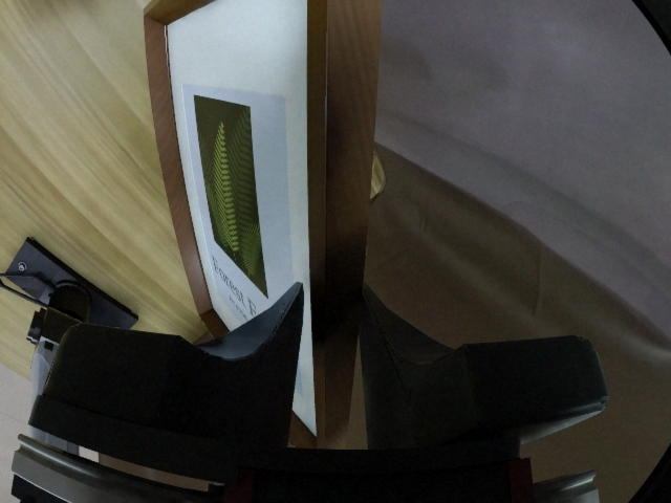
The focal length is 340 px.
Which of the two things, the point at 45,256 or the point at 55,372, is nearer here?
the point at 55,372

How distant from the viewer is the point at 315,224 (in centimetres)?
10.1

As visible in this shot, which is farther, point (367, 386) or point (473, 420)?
point (367, 386)

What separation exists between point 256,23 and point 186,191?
199 millimetres

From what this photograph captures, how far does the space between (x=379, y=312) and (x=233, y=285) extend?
18.2 cm

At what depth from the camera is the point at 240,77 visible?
0.139 metres

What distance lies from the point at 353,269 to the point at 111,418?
9.4 cm

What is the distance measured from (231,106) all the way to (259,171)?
39 millimetres

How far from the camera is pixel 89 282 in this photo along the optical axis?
0.401 metres

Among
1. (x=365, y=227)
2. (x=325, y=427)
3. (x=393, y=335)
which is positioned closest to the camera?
(x=393, y=335)

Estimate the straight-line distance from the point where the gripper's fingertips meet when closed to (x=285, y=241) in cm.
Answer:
3.1

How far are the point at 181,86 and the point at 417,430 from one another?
25.2cm

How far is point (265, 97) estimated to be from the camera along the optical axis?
13.0cm

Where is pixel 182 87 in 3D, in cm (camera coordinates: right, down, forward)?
(-11.0, -11.8, 21.1)

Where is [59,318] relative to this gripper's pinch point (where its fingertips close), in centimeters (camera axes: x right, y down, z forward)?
(-30.4, 6.2, 14.3)

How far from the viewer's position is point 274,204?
0.156 meters

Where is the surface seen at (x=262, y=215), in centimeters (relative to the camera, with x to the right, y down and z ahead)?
(-3.7, -1.8, 17.0)

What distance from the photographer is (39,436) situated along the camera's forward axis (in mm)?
178

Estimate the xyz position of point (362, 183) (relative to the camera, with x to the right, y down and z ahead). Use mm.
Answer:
(8, -20, 100)

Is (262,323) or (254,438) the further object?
(262,323)

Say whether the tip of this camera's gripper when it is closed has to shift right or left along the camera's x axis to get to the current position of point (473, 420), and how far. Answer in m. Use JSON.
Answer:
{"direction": "right", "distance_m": 0.017}

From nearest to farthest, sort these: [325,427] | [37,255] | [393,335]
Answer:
[393,335], [325,427], [37,255]

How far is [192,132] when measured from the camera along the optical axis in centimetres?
22.1

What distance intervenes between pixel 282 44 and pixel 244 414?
0.385ft

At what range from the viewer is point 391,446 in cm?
7.1

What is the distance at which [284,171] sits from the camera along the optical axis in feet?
0.453

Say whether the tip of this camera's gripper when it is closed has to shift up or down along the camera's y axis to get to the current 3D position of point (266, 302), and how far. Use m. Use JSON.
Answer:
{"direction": "down", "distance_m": 0.020}
